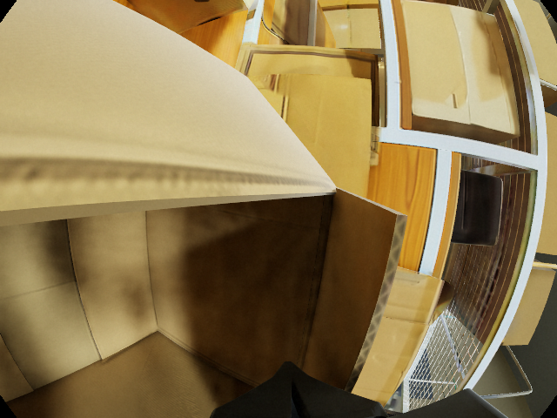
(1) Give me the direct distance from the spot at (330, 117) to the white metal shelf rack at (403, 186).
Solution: Around 16.5 cm.
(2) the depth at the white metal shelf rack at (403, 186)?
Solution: Around 33.6 cm.
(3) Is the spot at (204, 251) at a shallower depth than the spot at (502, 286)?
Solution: Yes.
